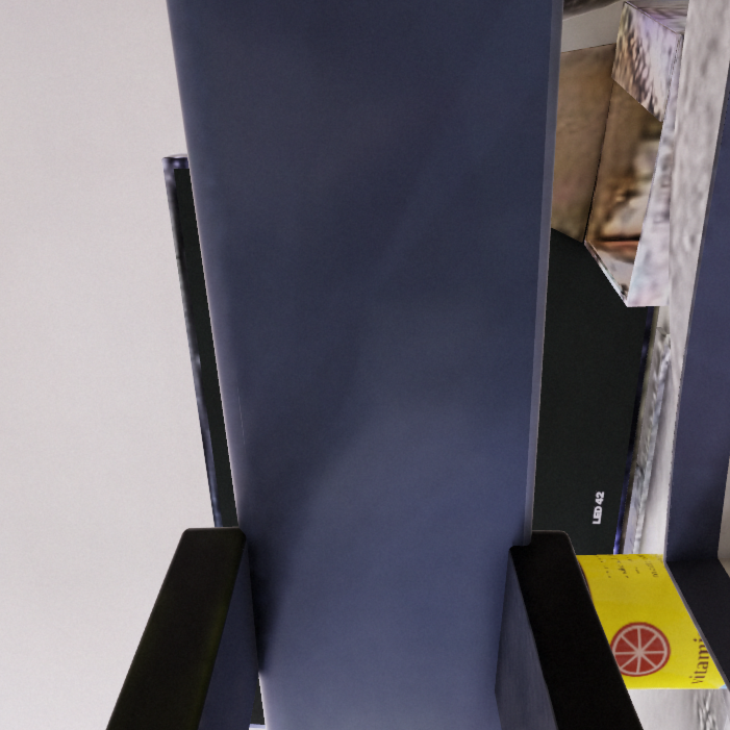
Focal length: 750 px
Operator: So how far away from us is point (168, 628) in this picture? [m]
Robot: around 0.07 m
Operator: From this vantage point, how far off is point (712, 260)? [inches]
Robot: around 11 in
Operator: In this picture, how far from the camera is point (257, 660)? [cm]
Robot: around 9 cm
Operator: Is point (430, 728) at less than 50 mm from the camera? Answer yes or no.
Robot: no
